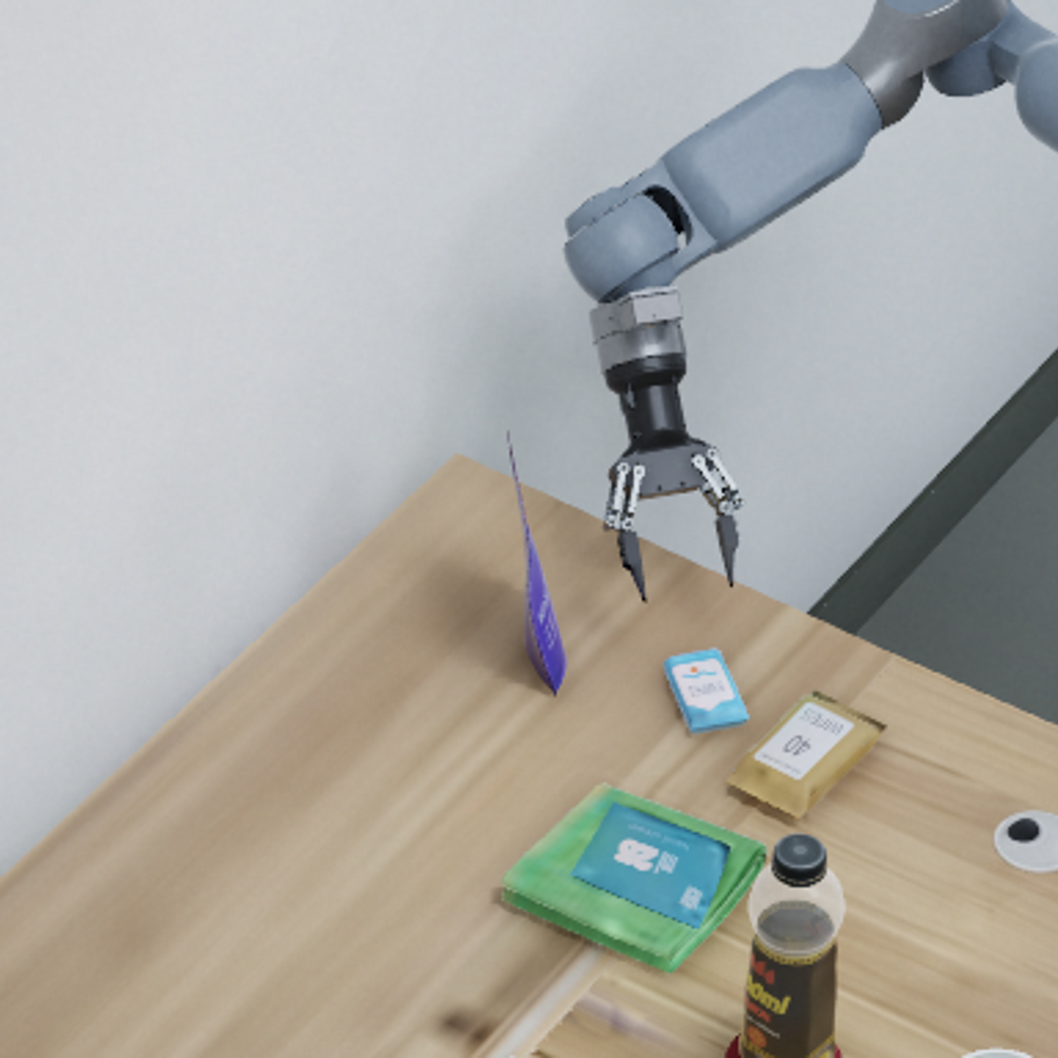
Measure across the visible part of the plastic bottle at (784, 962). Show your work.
True size ≈ 6.7 cm
Opposite edges: (749, 960), (836, 966)
Size in the image = √((836 - 749)² + (966 - 960)²) = 87 px
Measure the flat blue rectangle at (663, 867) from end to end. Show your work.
True size ≈ 11.1 cm
Opposite edges: (592, 838), (715, 888)
Size in the image = √((715 - 592)² + (888 - 838)²) = 133 px
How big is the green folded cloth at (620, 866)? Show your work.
True size ≈ 16.4 cm
Opposite edges: (544, 834), (729, 914)
Size in the image = √((729 - 544)² + (914 - 834)²) = 202 px
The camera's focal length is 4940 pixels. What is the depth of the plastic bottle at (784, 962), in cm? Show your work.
Depth = focal length × true size / size in the image = 4940 × 6.7 / 87 = 380.4 cm
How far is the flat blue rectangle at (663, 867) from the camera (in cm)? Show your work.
Depth = focal length × true size / size in the image = 4940 × 11.1 / 133 = 412.3 cm
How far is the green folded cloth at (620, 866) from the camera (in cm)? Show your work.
Depth = focal length × true size / size in the image = 4940 × 16.4 / 202 = 401.1 cm
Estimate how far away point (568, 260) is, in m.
4.16
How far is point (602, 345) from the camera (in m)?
4.14
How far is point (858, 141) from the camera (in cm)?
419.1
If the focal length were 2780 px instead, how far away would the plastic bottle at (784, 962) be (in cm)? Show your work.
Depth = focal length × true size / size in the image = 2780 × 6.7 / 87 = 214.1 cm
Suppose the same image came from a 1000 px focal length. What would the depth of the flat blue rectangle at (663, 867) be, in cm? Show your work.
Depth = focal length × true size / size in the image = 1000 × 11.1 / 133 = 83.5 cm
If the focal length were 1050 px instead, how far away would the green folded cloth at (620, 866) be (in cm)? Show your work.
Depth = focal length × true size / size in the image = 1050 × 16.4 / 202 = 85.2 cm
